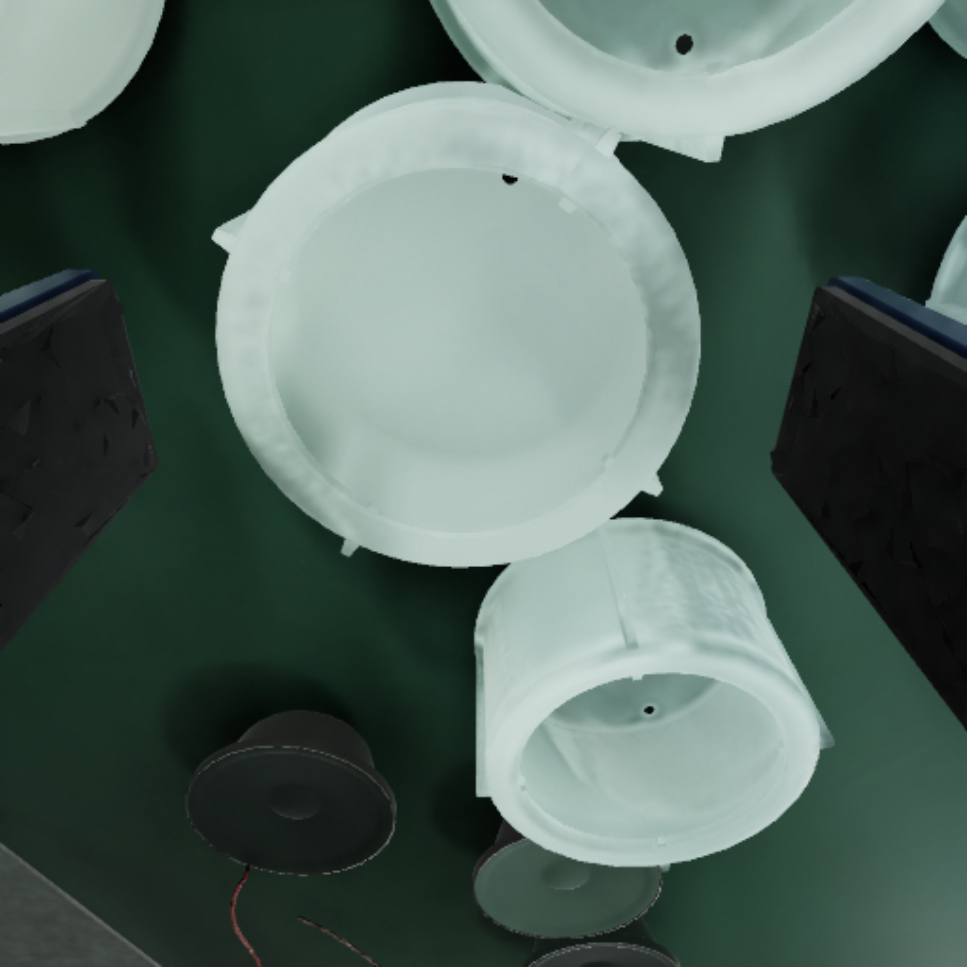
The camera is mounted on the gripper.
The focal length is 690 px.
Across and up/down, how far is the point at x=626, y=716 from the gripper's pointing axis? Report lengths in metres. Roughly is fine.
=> 0.04 metres to the right; 0.10 metres down
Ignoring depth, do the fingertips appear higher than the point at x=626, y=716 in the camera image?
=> yes
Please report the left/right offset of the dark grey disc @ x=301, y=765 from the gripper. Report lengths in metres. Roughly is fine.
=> 0.04 metres to the left
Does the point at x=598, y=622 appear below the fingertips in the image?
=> yes
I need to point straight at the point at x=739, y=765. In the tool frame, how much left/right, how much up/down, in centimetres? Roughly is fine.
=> 6 centimetres to the right; 10 centimetres down
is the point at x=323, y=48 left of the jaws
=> yes
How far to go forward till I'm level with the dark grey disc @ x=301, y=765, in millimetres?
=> approximately 26 millimetres
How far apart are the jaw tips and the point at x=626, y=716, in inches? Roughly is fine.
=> approximately 4 inches
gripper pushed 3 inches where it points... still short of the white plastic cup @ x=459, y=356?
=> no
